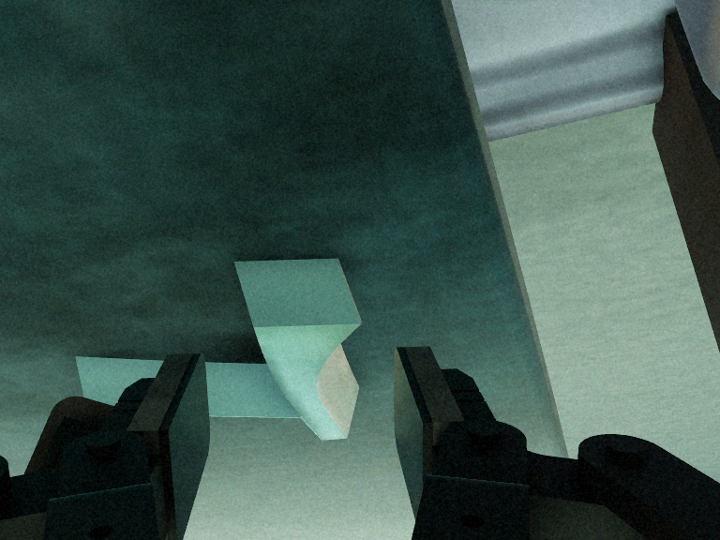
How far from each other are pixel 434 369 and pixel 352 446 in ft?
0.464

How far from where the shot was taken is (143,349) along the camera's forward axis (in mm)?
192

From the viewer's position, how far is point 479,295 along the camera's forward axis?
17.6 cm

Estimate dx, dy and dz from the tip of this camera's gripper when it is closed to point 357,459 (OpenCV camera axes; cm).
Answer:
(1.1, 4.4, 13.7)

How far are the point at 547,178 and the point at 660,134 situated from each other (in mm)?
746

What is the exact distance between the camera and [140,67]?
0.351 ft

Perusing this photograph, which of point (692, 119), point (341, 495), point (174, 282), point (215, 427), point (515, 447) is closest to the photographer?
point (515, 447)

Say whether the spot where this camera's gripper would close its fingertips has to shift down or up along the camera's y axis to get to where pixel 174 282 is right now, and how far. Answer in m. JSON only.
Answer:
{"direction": "up", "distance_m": 0.024}

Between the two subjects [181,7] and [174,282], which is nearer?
[181,7]

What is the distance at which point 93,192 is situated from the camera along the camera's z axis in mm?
132

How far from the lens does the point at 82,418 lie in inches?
6.32

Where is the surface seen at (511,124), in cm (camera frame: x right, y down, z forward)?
(12.5, -12.1, 65.3)

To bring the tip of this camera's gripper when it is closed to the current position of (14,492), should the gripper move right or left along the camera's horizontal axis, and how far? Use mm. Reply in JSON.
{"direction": "left", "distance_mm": 38}

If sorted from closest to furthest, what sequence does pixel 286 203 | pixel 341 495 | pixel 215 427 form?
1. pixel 286 203
2. pixel 215 427
3. pixel 341 495

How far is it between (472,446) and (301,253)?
2.30 inches

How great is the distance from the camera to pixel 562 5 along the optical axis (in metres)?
0.571

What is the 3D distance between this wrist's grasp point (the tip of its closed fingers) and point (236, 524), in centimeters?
25.8

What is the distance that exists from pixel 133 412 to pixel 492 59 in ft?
1.755

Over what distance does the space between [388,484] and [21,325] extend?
0.192 meters

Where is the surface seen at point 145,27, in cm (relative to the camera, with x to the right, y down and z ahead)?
(-2.8, -3.2, 10.1)

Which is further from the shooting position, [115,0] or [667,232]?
[667,232]

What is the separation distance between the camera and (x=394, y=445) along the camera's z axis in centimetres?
27.7

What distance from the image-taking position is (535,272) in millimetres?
1716

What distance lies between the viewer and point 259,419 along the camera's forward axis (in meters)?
0.244

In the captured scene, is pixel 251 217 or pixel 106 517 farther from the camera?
pixel 251 217

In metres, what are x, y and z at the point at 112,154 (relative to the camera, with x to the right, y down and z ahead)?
(-0.040, -0.019, 0.123)

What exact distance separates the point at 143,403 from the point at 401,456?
0.168 ft
